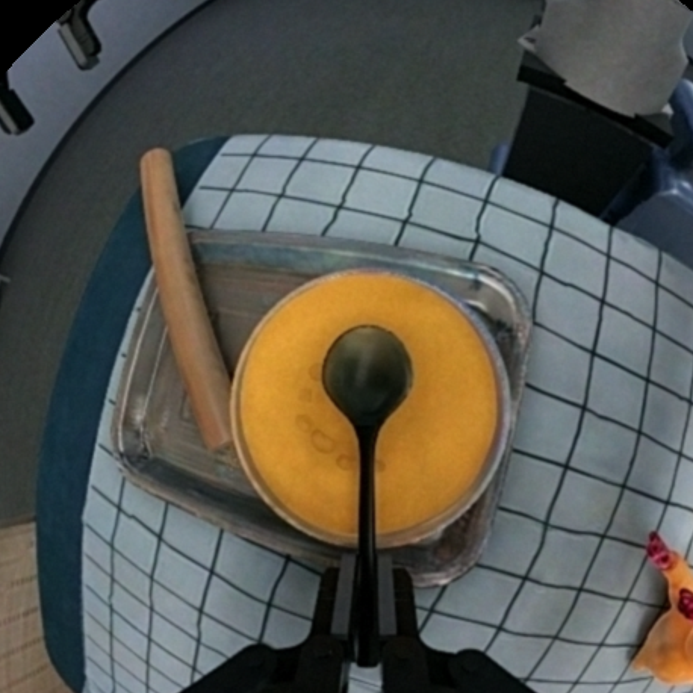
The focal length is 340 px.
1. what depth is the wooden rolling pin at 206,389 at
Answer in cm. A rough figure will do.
17 cm.
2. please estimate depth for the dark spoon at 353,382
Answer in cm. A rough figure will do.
14 cm.
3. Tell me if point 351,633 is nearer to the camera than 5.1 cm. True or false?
False.
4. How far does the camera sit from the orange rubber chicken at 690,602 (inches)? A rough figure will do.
2 in.
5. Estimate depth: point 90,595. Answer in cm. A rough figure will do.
19 cm.
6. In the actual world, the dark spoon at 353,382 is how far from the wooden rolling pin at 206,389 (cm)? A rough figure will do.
9 cm.
